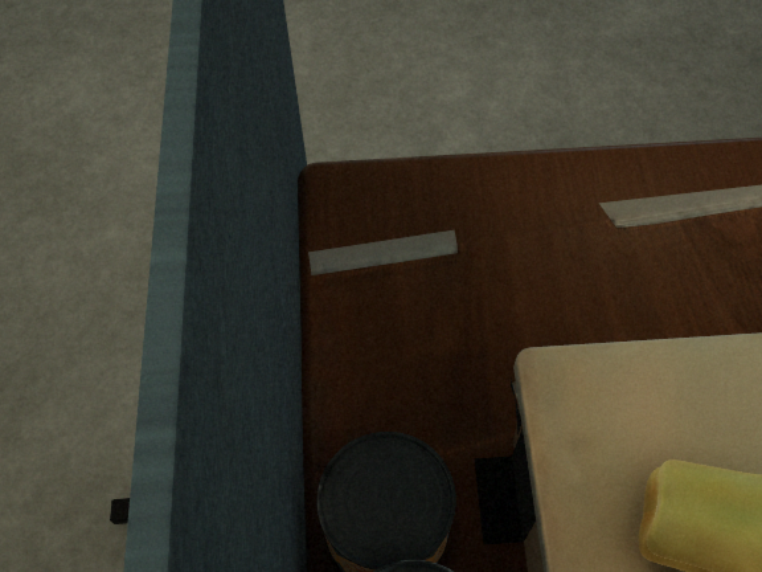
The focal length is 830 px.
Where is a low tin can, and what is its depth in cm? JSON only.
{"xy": [367, 486], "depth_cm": 39.1}
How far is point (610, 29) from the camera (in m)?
1.555
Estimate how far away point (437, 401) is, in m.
0.468
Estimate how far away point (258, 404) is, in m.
0.286
